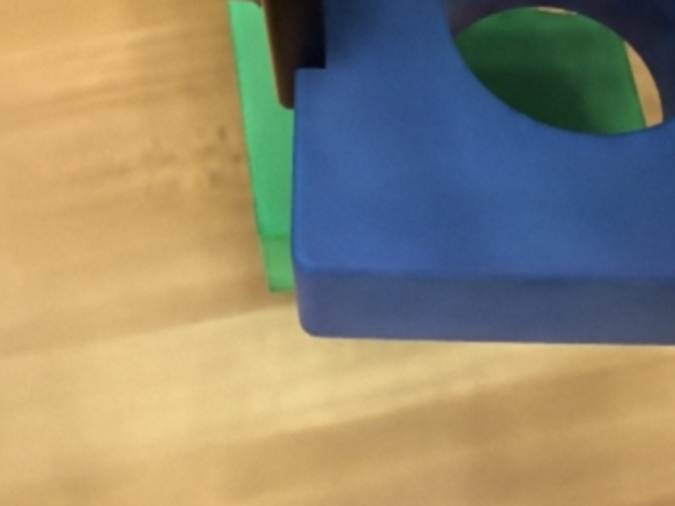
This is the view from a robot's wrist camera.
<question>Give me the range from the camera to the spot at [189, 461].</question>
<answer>Looks like 0.226 metres.</answer>
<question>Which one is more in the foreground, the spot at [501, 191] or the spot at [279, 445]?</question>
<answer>The spot at [501, 191] is in front.</answer>
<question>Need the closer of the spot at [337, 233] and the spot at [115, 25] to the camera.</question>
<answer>I'd say the spot at [337, 233].</answer>
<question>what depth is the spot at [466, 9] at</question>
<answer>Roughly 0.176 metres from the viewpoint.</answer>
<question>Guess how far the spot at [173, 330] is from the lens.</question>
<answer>I'd say 0.235 metres.</answer>
